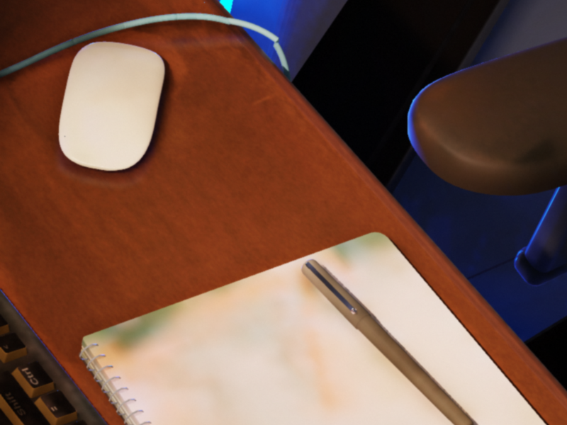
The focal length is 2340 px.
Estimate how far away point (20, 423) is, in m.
1.26
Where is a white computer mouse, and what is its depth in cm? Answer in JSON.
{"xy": [119, 137], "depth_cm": 144.1}
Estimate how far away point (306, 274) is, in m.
1.39
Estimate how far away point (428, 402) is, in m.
1.34
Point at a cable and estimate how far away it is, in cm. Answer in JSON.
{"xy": [52, 50], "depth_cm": 150.0}
